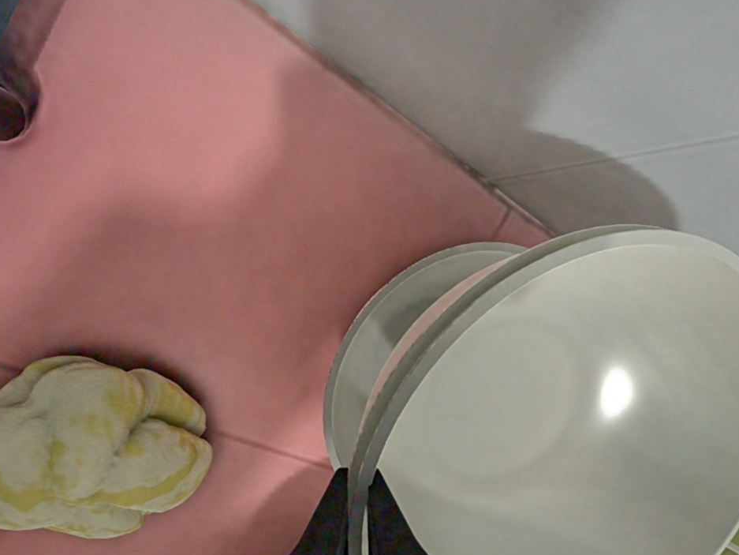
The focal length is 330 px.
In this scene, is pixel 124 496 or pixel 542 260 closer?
pixel 542 260

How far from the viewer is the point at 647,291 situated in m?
0.128

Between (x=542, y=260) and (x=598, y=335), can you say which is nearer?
(x=542, y=260)

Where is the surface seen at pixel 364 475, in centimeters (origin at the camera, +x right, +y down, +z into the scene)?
(-0.1, 4.9, 8.2)

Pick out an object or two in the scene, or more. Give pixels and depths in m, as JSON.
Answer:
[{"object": "yellowish white dish cloth", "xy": [80, 477], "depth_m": 0.139}]

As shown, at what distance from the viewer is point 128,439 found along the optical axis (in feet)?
0.483

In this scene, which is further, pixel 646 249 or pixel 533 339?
pixel 533 339

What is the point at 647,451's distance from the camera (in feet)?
0.500

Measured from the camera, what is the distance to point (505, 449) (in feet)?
0.519

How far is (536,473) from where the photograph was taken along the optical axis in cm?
16.3

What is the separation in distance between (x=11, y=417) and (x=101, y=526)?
0.221 feet

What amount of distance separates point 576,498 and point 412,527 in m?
0.083

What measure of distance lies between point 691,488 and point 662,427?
23 mm

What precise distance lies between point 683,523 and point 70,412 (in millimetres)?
259

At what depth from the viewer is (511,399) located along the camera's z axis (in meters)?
0.153

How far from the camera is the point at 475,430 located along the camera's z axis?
0.151 meters

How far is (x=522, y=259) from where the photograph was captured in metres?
0.088

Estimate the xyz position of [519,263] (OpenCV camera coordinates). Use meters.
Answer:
(0.039, -0.004, 0.088)
